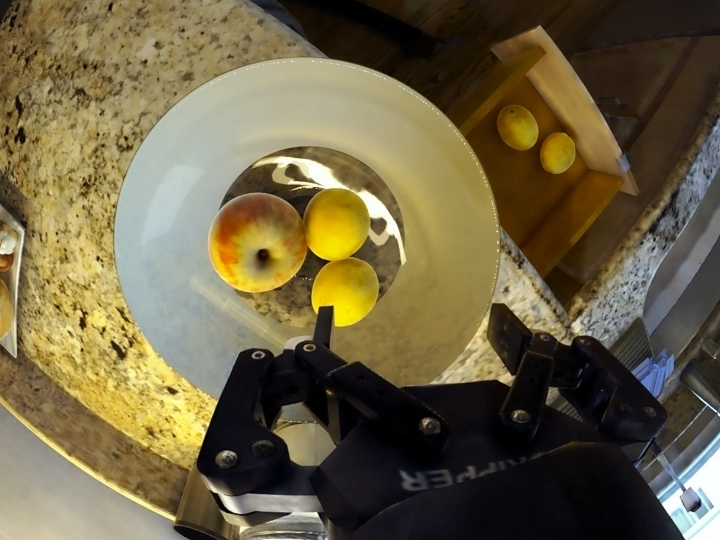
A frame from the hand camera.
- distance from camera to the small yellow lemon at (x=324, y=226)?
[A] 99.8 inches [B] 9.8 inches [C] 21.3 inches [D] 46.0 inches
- [B] 9.8 inches
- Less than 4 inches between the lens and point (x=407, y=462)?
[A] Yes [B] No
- [A] Yes
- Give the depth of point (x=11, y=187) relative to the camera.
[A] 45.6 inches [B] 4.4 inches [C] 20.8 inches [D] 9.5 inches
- [D] 9.5 inches
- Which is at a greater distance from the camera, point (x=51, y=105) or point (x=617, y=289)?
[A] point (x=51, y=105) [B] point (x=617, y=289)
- [B] point (x=617, y=289)
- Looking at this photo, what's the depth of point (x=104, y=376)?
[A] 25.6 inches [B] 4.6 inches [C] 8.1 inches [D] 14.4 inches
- [D] 14.4 inches
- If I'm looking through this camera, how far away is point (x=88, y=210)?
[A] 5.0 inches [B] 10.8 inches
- [B] 10.8 inches
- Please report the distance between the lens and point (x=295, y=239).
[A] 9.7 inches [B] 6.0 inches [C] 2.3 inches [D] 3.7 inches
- [A] 9.7 inches
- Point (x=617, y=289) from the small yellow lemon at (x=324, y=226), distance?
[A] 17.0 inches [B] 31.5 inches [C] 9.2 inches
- [A] 17.0 inches
